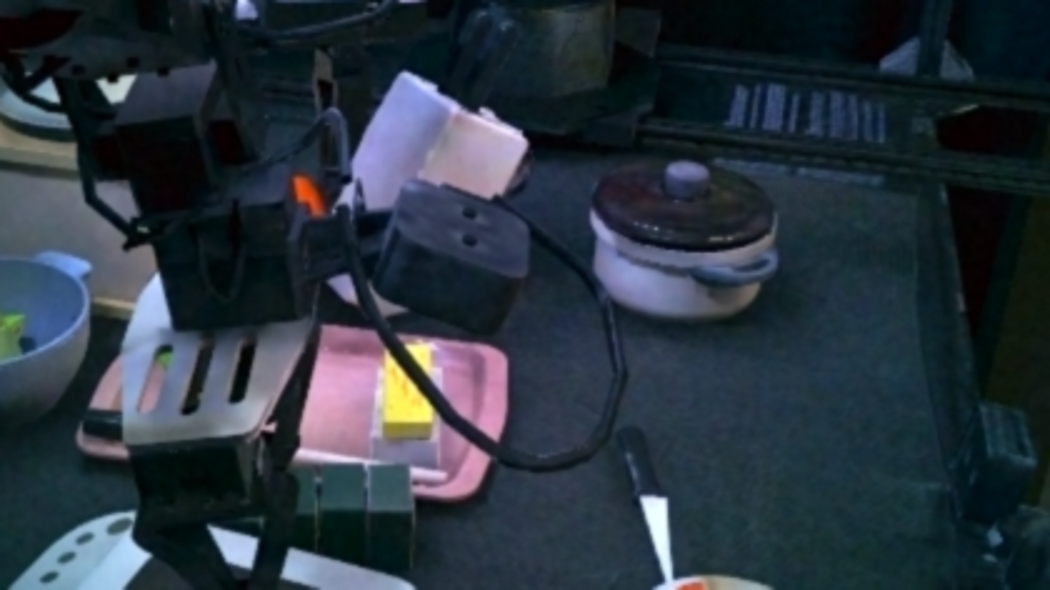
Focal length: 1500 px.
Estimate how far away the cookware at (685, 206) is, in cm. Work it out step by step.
Actual span ≈ 11.2 cm
Edge pixels: (593, 206), (772, 206)
Apparent span = 772 - 593 = 179 px
Depth = focal length * actual span / apparent span = 1500 * 11.2 / 179 = 93.9 cm
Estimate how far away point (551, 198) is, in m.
1.087
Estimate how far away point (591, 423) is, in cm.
83.7
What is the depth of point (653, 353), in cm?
90.4
